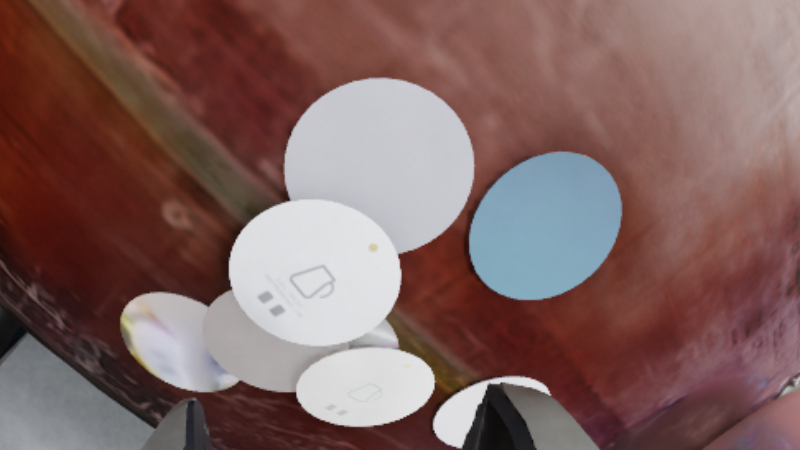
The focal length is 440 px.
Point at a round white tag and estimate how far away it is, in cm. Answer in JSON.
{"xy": [277, 261], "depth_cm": 12.7}
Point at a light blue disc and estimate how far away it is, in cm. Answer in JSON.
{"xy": [553, 193], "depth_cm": 11.8}
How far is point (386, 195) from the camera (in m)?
0.121
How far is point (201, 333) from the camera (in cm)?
14.7
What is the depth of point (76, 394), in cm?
22.5
